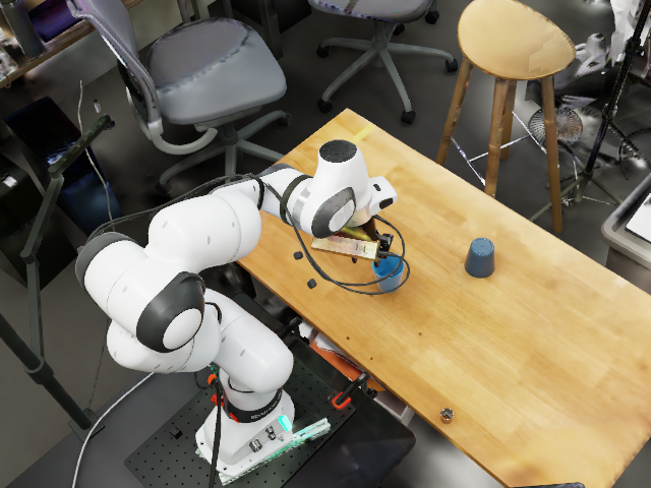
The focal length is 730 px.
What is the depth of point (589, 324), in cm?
171.1
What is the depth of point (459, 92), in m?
2.520
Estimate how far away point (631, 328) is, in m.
1.695
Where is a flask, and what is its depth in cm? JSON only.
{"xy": [26, 29], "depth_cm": 251.6}
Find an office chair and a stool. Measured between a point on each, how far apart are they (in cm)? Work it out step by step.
Office chair: at (358, 8), depth ≈ 287.3 cm
Stool: at (541, 50), depth ≈ 225.7 cm
Offset across the image ≈ 62.9 cm
Depth offset = 287.3 - 225.7 = 61.6 cm
Straight-line distance = √(offset across the image² + depth offset²) = √(62.9² + 61.6²) = 88.0 cm
